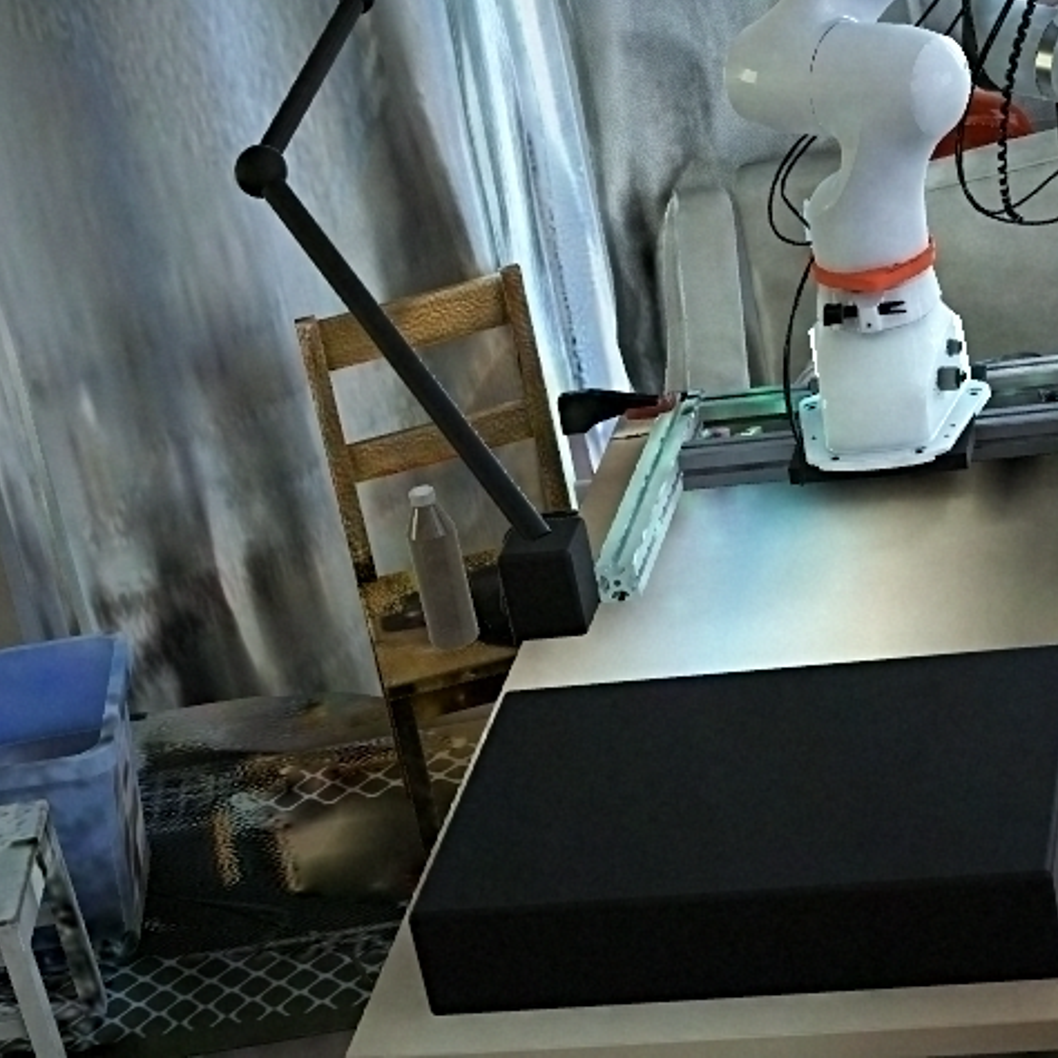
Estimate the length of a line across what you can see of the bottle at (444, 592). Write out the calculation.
Real size ≈ 20.7 cm
Edges: (420, 487), (457, 649)
Size in the image = √((457 − 420)² + (649 − 487)²) = 166 px
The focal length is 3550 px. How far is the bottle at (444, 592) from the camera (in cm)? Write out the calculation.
Distance from the camera = focal length × real size / size in the image = 3550 × 20.7 / 166 = 442.7 cm
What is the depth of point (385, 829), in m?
4.57
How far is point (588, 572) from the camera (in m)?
3.25
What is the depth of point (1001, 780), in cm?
264.5
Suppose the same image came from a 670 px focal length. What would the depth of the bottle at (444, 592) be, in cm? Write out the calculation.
Distance from the camera = focal length × real size / size in the image = 670 × 20.7 / 166 = 83.5 cm
